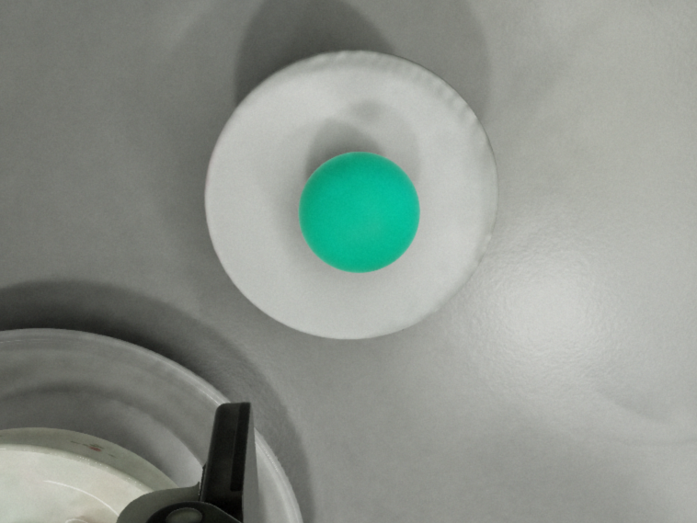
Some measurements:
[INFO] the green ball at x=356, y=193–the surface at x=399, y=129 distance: 45 mm.
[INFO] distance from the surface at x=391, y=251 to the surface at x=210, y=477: 145 mm.
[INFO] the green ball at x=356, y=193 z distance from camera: 254 mm.
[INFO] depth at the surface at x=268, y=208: 291 mm.
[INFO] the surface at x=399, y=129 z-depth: 287 mm.
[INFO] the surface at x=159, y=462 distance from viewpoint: 384 mm.
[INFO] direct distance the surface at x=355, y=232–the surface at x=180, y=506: 150 mm.
